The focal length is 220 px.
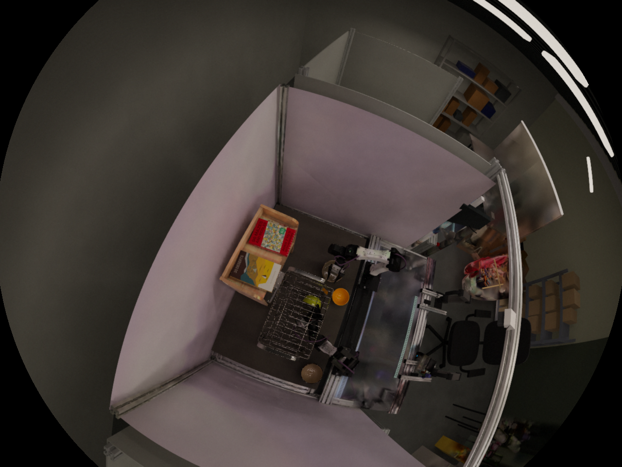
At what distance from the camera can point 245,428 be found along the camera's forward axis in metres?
0.531

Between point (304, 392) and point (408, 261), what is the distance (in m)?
1.204

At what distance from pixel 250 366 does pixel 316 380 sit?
40.6cm

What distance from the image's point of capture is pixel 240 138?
66.4 cm

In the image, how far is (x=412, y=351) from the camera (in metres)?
1.279

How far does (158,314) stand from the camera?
19.56 inches

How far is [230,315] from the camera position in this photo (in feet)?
4.048

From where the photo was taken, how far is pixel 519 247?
529 millimetres

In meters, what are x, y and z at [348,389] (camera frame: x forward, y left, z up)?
(1.142, -0.244, -1.013)

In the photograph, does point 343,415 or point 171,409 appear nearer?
point 171,409

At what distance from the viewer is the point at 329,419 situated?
84.6 centimetres

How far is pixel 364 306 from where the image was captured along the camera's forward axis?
4.499 feet

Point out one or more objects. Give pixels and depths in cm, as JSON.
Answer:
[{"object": "silver dish rack", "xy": [278, 352], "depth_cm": 83.3}, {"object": "red book", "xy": [274, 240], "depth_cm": 98.5}, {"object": "dark-rimmed bowl", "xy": [316, 371], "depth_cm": 112.9}, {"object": "yellow book", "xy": [249, 275], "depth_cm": 90.9}]

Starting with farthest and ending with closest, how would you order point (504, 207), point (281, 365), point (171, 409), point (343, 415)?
point (281, 365) → point (343, 415) → point (504, 207) → point (171, 409)

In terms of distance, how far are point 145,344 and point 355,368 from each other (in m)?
1.219

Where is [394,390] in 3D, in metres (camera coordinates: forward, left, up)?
(1.161, -0.580, -1.091)

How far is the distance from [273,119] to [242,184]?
1.090ft

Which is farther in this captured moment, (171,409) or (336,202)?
(336,202)
